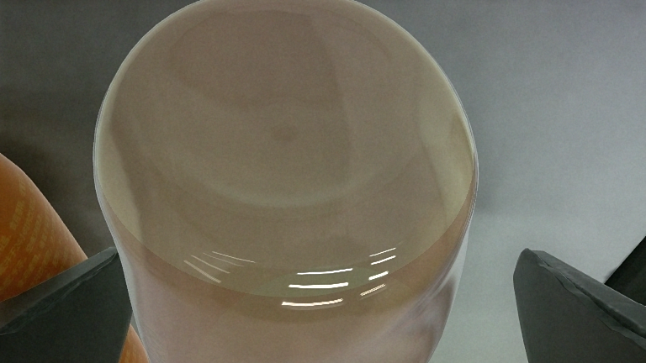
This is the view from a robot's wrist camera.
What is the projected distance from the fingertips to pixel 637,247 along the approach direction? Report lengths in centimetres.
1.9 cm

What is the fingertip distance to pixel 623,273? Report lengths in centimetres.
8.9 cm

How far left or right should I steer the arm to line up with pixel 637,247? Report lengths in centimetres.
right 8.3 cm

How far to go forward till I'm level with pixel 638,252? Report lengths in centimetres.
1.8 cm

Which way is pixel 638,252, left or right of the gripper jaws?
right

